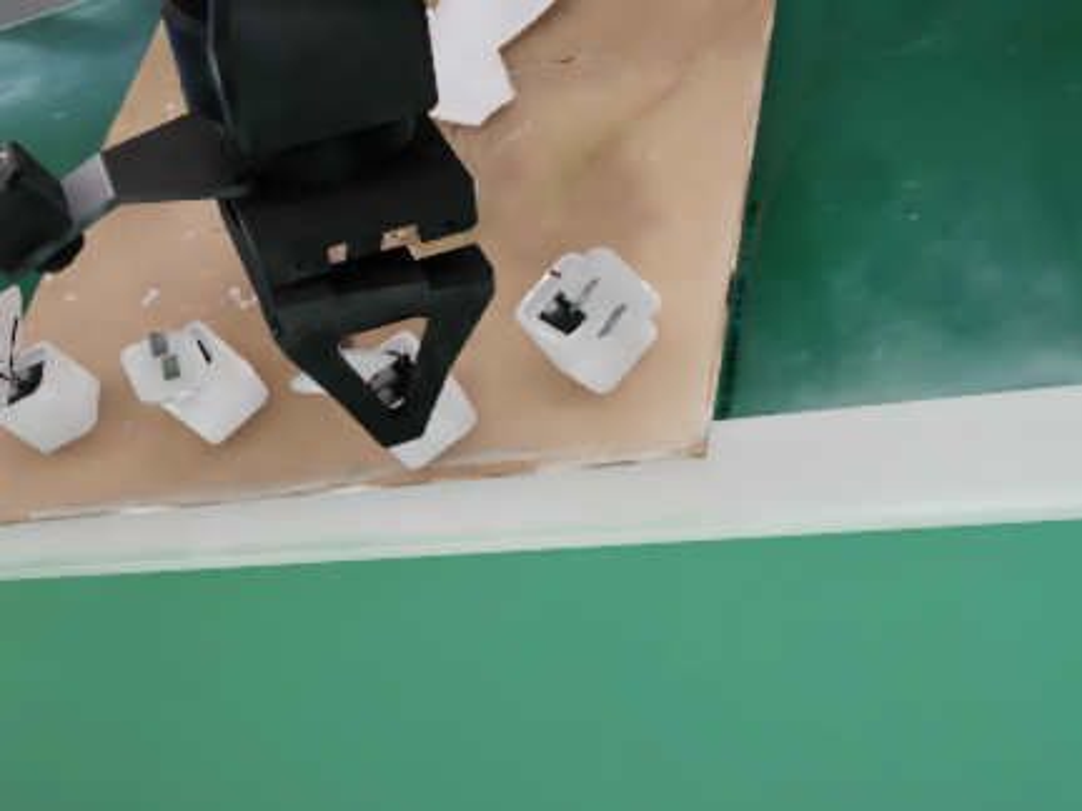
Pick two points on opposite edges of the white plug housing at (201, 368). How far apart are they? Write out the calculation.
Physical size ≈ 3.3 cm
Endpoints: (165, 405), (225, 345)
Size in the image = sqrt((225 - 165)^2 + (405 - 345)^2) = 85 px
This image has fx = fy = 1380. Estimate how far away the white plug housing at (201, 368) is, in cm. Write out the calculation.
Distance = focal length * physical size / size in the image = 1380 * 3.3 / 85 = 53.6 cm
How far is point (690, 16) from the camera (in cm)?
56.9
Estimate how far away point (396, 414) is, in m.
0.457
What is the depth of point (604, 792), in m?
0.420
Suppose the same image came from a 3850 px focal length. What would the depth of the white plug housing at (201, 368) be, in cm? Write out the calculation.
Distance = focal length * physical size / size in the image = 3850 * 3.3 / 85 = 149.5 cm
